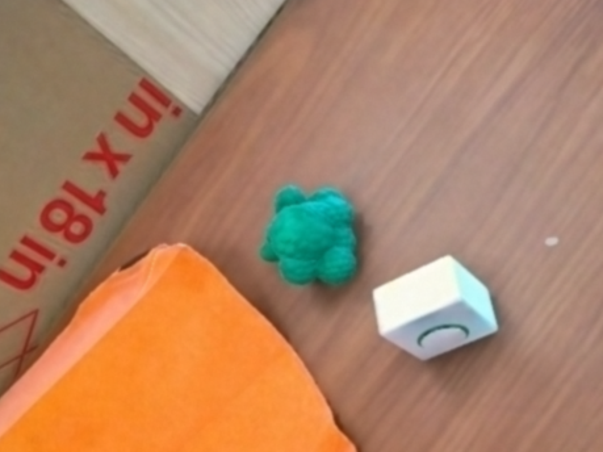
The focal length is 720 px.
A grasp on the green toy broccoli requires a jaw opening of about 1.7 inches.
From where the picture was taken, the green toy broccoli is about 12.9 inches away.
